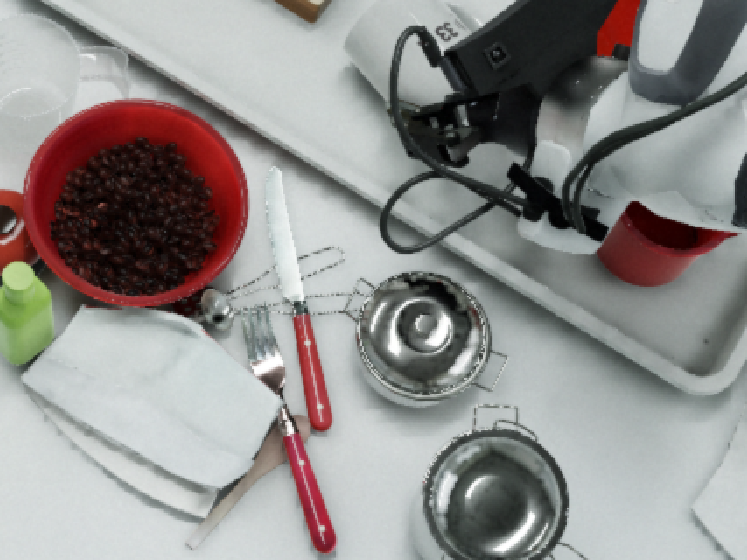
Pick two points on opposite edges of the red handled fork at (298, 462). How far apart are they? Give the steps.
Physical span ~ 11.0 cm
Edges: (281, 411), (328, 552)
Span in the image = sqrt((328 - 281)**2 + (552 - 411)**2) = 149 px
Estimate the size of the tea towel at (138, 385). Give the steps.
Physical span ~ 16.7 cm
Edges: (68, 325), (242, 475)
Span in the image = sqrt((242 - 68)**2 + (475 - 325)**2) = 230 px
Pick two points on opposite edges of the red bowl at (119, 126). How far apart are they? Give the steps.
Physical span ~ 16.4 cm
Edges: (22, 202), (249, 202)
Span in the image = 249 - 22 = 227 px
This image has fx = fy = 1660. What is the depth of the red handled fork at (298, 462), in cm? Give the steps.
Distance = focal length * physical span / span in the image = 1660 * 11.0 / 149 = 122.6 cm
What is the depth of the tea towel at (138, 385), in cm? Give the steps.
Distance = focal length * physical span / span in the image = 1660 * 16.7 / 230 = 120.5 cm
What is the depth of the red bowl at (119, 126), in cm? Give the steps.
Distance = focal length * physical span / span in the image = 1660 * 16.4 / 227 = 119.9 cm
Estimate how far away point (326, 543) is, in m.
1.173
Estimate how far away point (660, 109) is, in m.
1.017
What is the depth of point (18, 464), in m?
1.188
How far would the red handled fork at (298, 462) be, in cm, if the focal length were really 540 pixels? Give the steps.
Distance = focal length * physical span / span in the image = 540 * 11.0 / 149 = 39.9 cm
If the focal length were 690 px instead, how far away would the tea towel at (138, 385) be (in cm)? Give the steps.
Distance = focal length * physical span / span in the image = 690 * 16.7 / 230 = 50.1 cm
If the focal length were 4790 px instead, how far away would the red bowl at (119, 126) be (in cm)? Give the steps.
Distance = focal length * physical span / span in the image = 4790 * 16.4 / 227 = 346.1 cm
